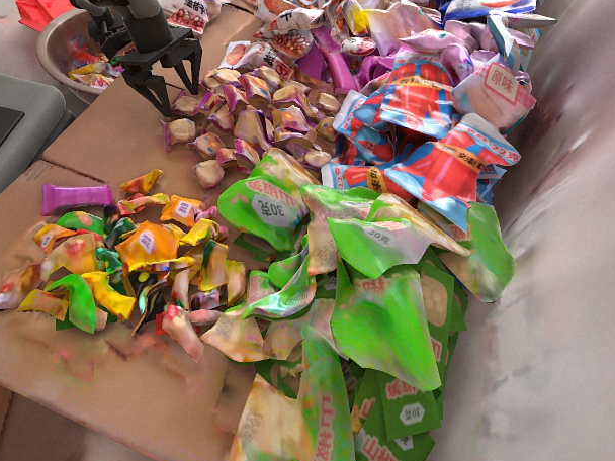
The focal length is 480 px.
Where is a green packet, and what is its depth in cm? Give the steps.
Pixel: (269, 205)
Edge pixels: (240, 180), (306, 213)
Apparent size = sqrt((306 - 240)**2 + (213 - 180)**2) = 74 px
Actual size ~ 10.1 cm
Depth = focal length * actual size / apparent size = 480 * 10.1 / 74 = 65.5 cm
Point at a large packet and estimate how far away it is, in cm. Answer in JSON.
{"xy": [289, 332], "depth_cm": 51.1}
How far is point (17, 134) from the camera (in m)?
1.10
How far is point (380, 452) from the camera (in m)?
0.47
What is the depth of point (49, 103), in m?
1.18
